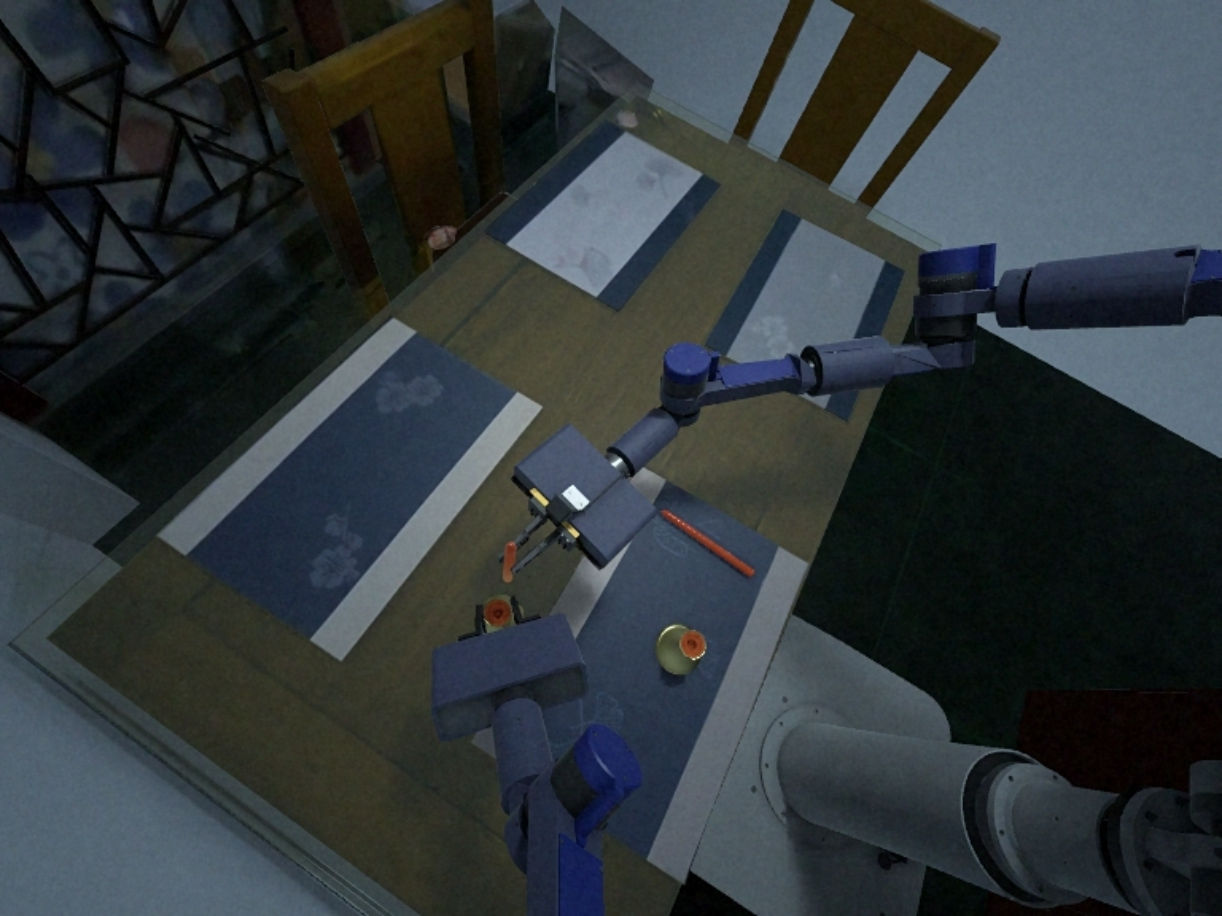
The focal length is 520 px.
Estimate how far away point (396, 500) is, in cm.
75.1
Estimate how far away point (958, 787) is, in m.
0.65
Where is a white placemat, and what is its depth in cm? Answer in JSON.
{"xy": [575, 209], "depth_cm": 104.9}
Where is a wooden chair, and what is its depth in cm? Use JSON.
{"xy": [817, 150], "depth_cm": 162.5}
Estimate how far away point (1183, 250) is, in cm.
47.9
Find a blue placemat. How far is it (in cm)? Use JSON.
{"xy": [284, 531], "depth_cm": 71.0}
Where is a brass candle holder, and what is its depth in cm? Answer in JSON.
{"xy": [670, 644], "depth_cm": 71.2}
